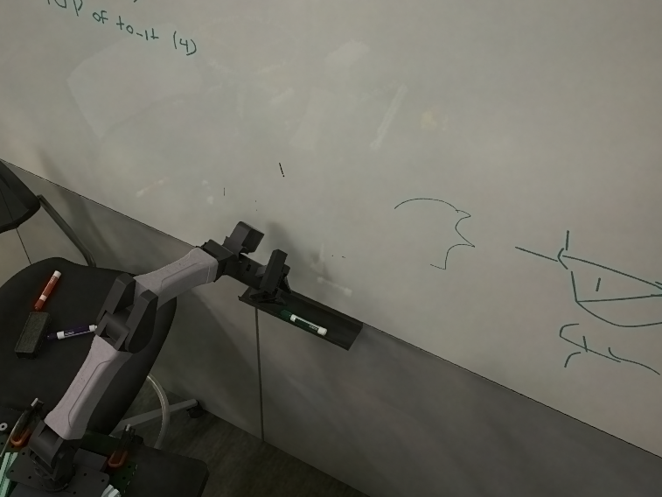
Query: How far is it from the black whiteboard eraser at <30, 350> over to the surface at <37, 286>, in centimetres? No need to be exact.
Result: Roughly 24 cm.
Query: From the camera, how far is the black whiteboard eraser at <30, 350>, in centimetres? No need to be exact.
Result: Roughly 176 cm.
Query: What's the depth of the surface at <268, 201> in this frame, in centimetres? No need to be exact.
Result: Roughly 159 cm.
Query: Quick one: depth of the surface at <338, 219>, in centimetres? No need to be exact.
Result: Roughly 151 cm.
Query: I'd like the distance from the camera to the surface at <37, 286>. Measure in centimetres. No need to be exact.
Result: Roughly 194 cm.
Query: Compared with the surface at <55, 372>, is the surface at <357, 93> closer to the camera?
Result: Yes.
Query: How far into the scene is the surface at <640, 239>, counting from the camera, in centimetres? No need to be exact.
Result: Roughly 118 cm.
